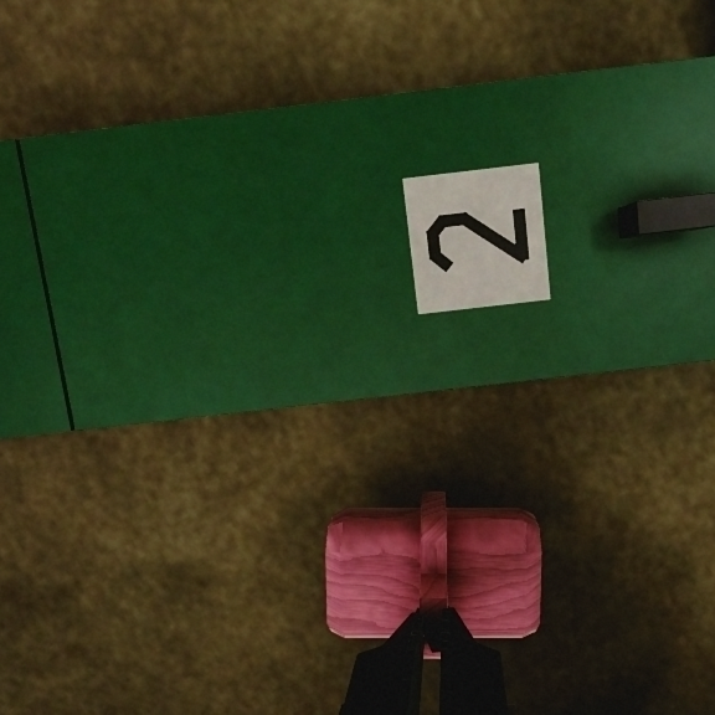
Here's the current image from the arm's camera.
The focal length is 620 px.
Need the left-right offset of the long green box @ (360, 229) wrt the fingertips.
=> left by 0.021 meters
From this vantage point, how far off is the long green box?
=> 0.183 meters
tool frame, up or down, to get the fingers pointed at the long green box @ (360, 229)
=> up
